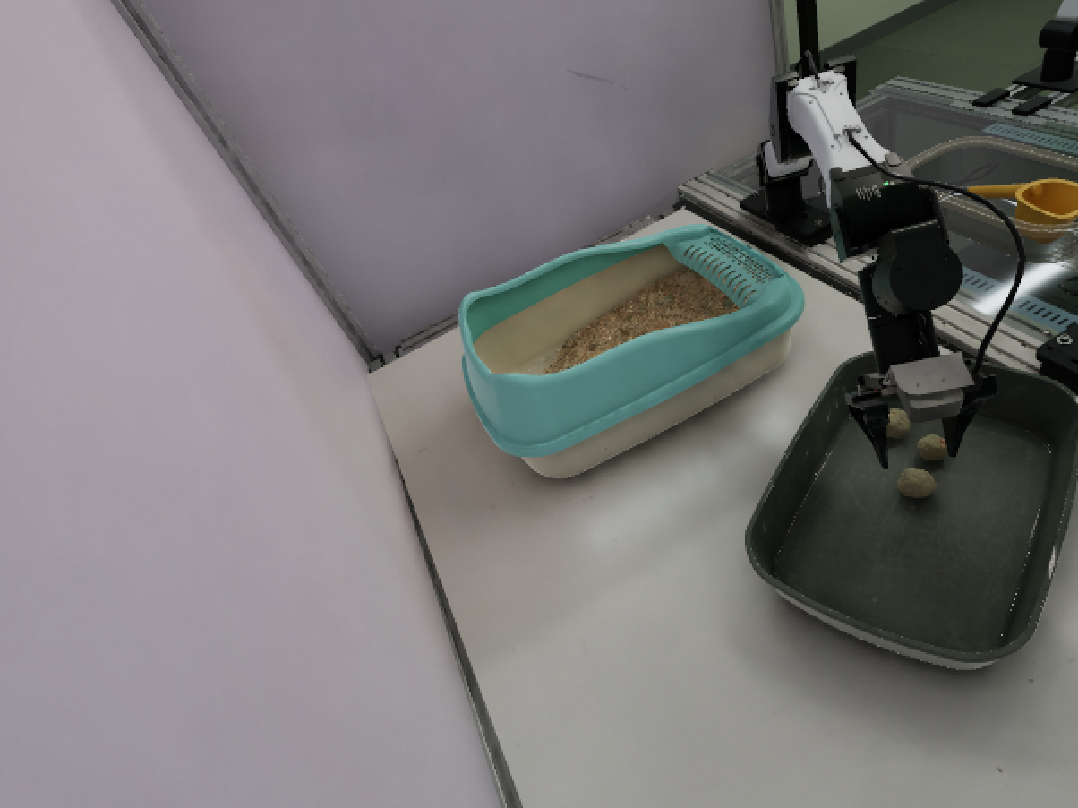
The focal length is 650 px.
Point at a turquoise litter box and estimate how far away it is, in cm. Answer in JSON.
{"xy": [550, 305], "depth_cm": 104.7}
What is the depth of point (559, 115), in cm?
121.1
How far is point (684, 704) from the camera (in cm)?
61.4
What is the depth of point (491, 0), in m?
1.064
